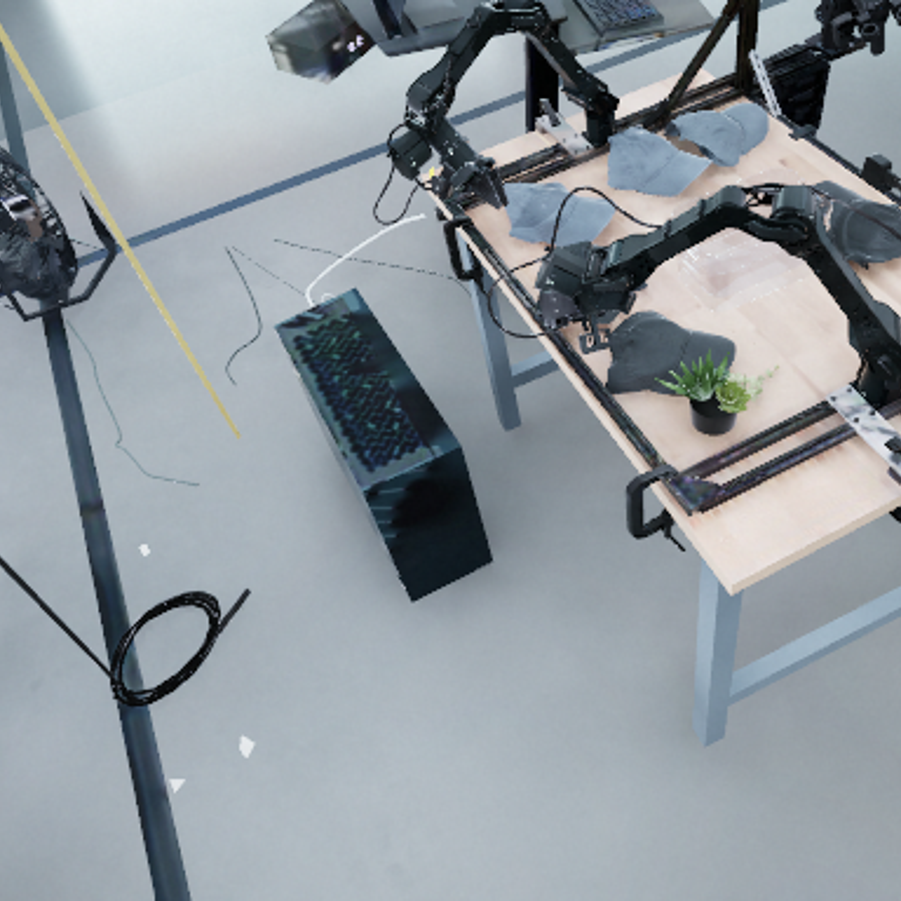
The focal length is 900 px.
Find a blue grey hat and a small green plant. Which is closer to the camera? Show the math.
Blue grey hat: at (629, 156), depth ≈ 187.4 cm
Small green plant: at (719, 400), depth ≈ 138.3 cm
Comparison: 138.3 < 187.4
Answer: small green plant
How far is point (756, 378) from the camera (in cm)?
150.7
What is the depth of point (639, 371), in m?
1.506
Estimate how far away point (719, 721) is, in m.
1.882
